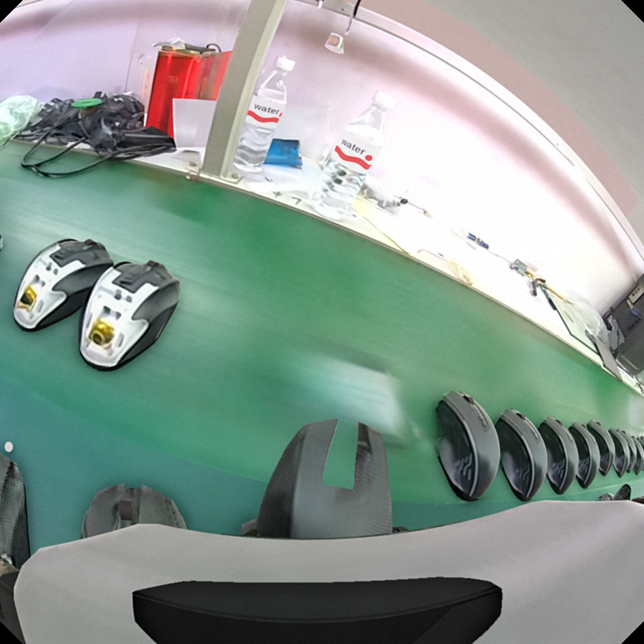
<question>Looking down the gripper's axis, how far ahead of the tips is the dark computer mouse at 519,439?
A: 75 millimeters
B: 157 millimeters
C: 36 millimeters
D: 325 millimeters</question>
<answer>B</answer>
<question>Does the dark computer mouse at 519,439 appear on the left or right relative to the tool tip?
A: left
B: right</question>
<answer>B</answer>
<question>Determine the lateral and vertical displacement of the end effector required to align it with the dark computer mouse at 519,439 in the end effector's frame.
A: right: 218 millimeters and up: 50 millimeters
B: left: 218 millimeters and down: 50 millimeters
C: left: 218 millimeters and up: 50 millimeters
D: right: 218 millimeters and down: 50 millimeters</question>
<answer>D</answer>
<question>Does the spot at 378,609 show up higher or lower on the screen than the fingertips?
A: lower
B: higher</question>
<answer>A</answer>
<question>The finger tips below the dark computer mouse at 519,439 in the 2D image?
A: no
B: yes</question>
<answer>B</answer>
